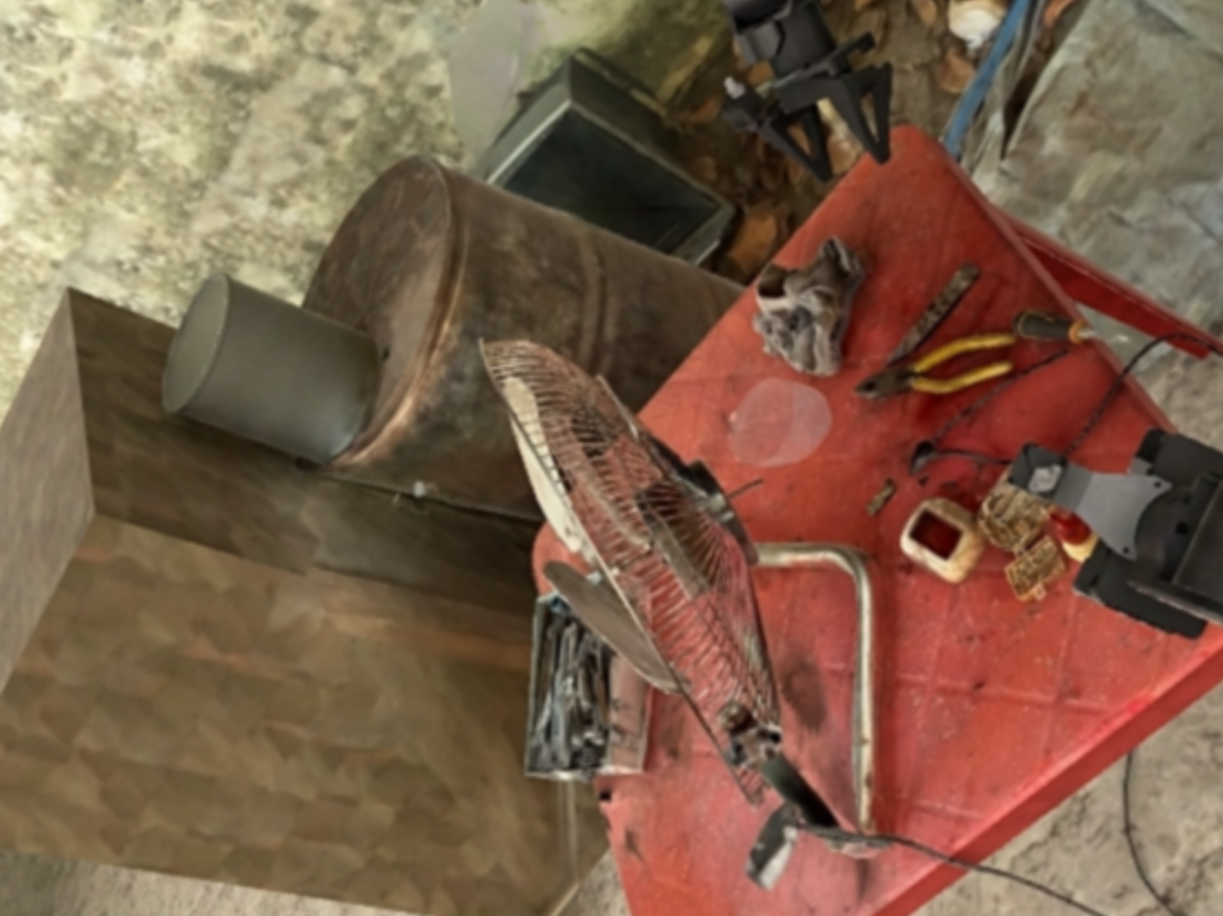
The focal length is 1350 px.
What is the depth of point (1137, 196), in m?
1.91
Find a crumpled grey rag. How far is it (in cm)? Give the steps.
Position in the image: (823, 296)
Opposite edges: (789, 359), (818, 249)
Size in pixels = sqrt((818 - 789)^2 + (359 - 249)^2) = 114 px
Actual size: about 11.9 cm
Depth = focal length * actual size / size in pixels = 1350 * 11.9 / 114 = 140.9 cm
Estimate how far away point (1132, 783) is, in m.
1.68
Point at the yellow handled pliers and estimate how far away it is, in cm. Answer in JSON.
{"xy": [875, 390], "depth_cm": 130.5}
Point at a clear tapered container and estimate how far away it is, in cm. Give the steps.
Position in the image: (757, 436)
Opposite edges: (731, 422), (831, 422)
Size in pixels = 831 - 731 = 100 px
Actual size: about 10.5 cm
Depth = focal length * actual size / size in pixels = 1350 * 10.5 / 100 = 141.8 cm
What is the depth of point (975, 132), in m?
2.19
